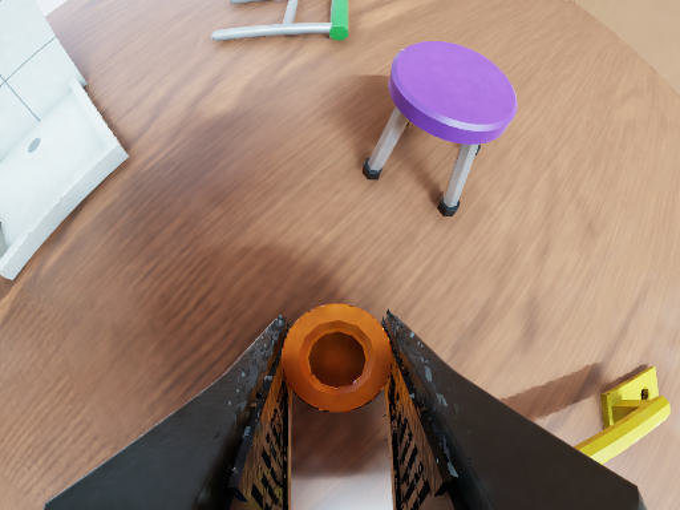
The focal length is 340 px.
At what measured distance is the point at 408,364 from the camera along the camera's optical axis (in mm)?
65

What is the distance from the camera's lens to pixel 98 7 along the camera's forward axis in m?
0.207

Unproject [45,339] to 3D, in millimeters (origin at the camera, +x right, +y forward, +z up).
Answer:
(-139, 114, -40)

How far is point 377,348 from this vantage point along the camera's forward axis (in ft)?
0.242

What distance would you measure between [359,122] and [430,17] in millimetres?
123

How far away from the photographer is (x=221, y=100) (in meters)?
0.159

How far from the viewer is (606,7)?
21.4 cm

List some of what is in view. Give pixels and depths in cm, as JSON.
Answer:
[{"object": "stool", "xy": [433, 97], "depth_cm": 9.5}, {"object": "grab rail", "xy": [623, 421], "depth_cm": 8.4}, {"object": "hand rail", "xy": [340, 25], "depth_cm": 16.6}, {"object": "orange tapered cylinder", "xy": [347, 371], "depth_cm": 7.8}]

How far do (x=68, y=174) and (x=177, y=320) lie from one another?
0.357 feet

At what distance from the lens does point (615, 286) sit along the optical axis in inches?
5.21

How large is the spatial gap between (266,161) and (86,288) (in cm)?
10.2

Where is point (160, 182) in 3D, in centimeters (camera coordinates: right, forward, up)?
(-8.4, 14.1, 3.4)

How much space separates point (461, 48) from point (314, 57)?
0.314 ft

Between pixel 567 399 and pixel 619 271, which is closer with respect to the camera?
pixel 567 399

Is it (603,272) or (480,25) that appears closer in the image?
(603,272)

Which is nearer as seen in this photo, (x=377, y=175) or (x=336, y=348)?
(x=336, y=348)

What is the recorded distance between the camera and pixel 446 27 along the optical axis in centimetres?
19.0

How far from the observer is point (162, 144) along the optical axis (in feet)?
0.488
